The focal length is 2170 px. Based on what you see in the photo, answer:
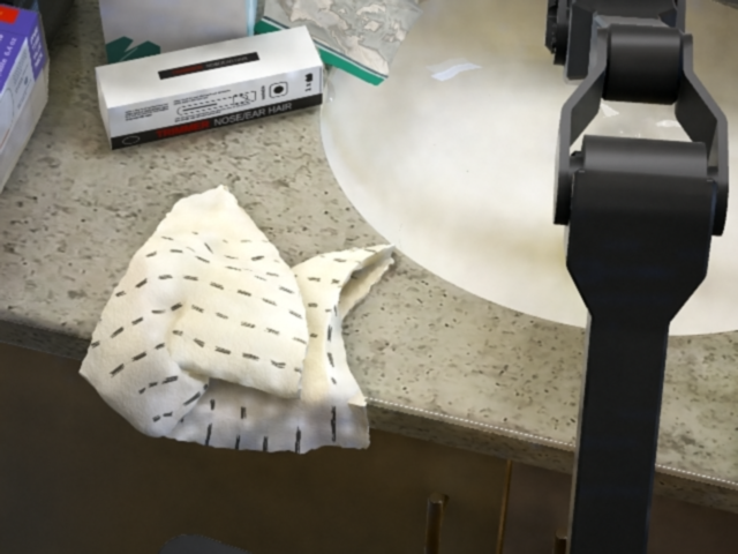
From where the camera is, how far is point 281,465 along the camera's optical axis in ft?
4.987

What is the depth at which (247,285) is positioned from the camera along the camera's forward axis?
139.2 centimetres

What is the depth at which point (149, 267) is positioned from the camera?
1390mm

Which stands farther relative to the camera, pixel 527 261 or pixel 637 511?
pixel 527 261

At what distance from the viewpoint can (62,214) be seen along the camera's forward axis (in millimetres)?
1485

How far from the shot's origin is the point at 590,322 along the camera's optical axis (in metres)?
1.074

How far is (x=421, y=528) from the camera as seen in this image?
1.534 meters

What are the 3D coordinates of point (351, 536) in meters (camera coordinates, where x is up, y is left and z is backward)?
(-0.187, 0.013, -1.567)

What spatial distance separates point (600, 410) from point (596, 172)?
4.82 inches

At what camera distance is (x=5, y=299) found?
4.718 feet

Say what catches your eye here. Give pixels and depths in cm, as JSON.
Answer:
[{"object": "white box", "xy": [242, 85], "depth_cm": 151.3}, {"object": "cream patterned cloth", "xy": [225, 374], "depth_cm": 136.4}]

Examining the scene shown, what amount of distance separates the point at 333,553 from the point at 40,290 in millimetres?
311

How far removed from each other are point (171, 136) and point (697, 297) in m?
0.405

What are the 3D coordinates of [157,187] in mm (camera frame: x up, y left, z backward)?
(62, 146, -1501)

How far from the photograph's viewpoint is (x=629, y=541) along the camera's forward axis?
3.612 ft

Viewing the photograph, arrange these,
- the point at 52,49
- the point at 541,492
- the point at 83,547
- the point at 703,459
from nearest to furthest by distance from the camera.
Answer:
the point at 703,459
the point at 541,492
the point at 52,49
the point at 83,547

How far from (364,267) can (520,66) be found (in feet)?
1.137

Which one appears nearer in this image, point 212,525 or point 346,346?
point 346,346
